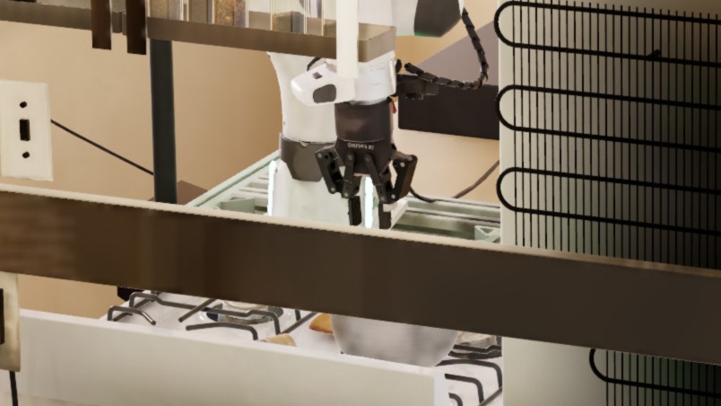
<question>Depth of the spice jar near (288, 19) from the viewer in metres?</question>
<answer>3.76</answer>
<question>Which sits in front relative to the camera, the surface at (325, 139) or the surface at (651, 354)?</question>
<answer>surface at (651, 354)</answer>
<question>Is the camera closer to the surface at (273, 335) than to the surface at (674, 23)? Reply YES or NO.</question>
<answer>NO</answer>
<question>Which has the larger depth value, the surface at (311, 79) or the surface at (522, 168)?</question>
<answer>surface at (311, 79)</answer>
<question>Can you tell how far the surface at (239, 365) is from the camera in metres?</question>
<answer>3.96</answer>
<question>Let me check the distance from the surface at (674, 23) to the surface at (325, 139). Measure in metres.</question>
<answer>1.10</answer>
<question>If you stretched a string from the spice jar near (288, 19) straight to the surface at (522, 168), how long would it be in metres?</question>
<answer>0.31</answer>
<question>How far does the surface at (273, 335) sit from the surface at (311, 79) in metres?</question>
<answer>0.34</answer>
